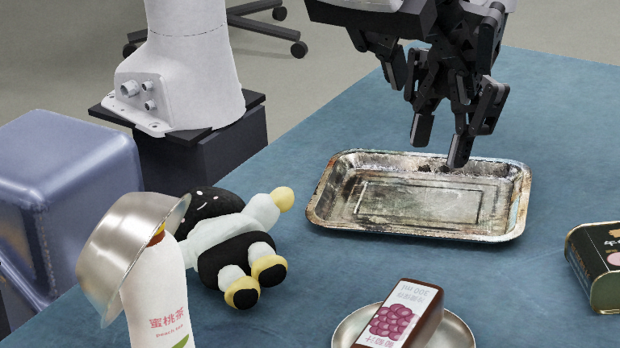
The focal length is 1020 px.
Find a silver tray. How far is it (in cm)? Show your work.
Pixel: (500, 184)
Edge pixels: (317, 184), (527, 203)
Size in the image = √((527 - 317)² + (203 - 184)²) = 211 px
Physical size ≈ 25.6 cm
Distance = focal length × physical size / size in the image = 1020 × 25.6 / 211 = 123.8 cm
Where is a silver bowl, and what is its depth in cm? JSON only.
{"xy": [118, 237], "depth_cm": 82.9}
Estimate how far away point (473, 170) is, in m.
1.29
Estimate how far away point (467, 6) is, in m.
0.77
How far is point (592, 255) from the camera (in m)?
1.04
